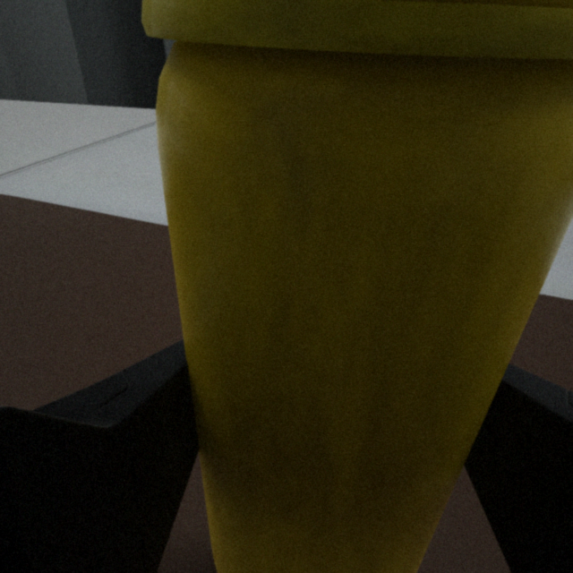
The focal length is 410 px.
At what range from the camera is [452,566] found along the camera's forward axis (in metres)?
0.19

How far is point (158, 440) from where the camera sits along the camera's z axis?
0.07 metres

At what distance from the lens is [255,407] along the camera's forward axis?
2.45 inches

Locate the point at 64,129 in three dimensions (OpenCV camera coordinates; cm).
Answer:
(-48.7, -34.5, 89.9)

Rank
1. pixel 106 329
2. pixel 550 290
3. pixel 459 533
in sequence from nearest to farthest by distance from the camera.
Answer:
pixel 459 533 < pixel 106 329 < pixel 550 290

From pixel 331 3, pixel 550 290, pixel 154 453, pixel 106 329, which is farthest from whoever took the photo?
pixel 550 290

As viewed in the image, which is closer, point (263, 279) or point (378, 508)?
point (263, 279)

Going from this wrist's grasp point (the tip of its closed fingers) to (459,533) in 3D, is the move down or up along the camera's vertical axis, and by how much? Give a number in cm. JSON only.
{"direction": "down", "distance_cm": 10.6}

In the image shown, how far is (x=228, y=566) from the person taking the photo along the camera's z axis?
103 mm

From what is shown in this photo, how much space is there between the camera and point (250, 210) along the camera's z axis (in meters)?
0.04

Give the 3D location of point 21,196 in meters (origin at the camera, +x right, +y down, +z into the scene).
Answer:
(-0.363, -0.124, 0.562)

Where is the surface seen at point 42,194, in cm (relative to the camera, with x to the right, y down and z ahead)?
(-33.9, -12.8, 56.9)

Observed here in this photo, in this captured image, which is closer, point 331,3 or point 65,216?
point 331,3

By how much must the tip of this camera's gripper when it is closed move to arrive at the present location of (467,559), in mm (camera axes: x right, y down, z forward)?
(77, 112, 85)

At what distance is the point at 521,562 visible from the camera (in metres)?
0.07

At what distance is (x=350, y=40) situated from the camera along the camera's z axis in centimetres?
3.4

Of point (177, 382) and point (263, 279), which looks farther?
point (177, 382)

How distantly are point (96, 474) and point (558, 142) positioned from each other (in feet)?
0.21

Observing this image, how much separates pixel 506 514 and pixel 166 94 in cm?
9.0

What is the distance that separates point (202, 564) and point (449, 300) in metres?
0.20

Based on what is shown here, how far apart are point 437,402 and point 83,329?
326mm

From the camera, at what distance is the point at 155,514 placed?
71 millimetres

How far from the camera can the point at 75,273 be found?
15.48 inches

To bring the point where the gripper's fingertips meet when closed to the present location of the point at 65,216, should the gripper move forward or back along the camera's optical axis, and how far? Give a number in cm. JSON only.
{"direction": "forward", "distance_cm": 38.7}

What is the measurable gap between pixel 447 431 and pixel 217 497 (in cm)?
5.3

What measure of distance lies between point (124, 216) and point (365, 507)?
512 mm

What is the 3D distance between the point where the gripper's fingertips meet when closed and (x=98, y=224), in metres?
0.45
